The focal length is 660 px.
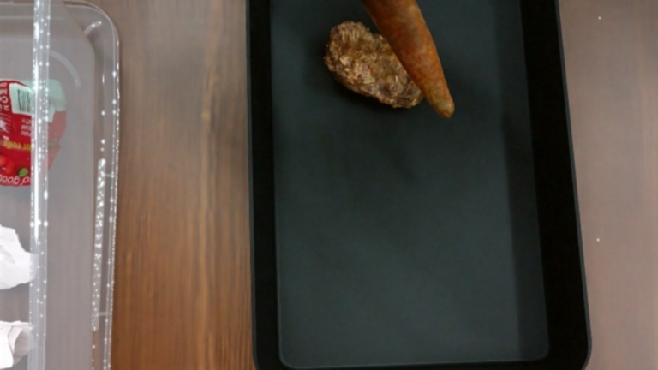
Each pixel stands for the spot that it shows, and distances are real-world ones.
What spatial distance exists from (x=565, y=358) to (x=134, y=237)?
272 mm

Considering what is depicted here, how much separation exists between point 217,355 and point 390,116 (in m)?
0.186

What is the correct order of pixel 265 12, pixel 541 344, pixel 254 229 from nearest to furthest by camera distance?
pixel 254 229, pixel 541 344, pixel 265 12

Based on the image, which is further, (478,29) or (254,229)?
(478,29)

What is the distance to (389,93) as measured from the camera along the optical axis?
0.407 m

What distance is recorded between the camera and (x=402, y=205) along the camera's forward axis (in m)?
0.415

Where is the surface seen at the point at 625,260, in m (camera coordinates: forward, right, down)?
(0.410, 0.184, 0.047)

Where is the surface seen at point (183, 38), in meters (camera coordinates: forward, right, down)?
(0.439, -0.097, -0.098)

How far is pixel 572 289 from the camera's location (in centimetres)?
37.5

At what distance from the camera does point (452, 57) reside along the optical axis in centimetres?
43.0

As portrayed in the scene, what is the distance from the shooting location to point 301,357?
1.322ft

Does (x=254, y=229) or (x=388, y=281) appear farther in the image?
(x=388, y=281)

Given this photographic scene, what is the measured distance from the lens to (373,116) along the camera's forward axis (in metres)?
0.425

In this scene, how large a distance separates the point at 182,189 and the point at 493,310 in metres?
0.210

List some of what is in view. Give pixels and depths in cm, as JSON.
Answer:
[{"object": "orange brown carrot", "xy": [413, 38], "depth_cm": 29.2}]

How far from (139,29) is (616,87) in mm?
317

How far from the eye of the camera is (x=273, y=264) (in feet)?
1.345

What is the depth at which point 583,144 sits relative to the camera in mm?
422
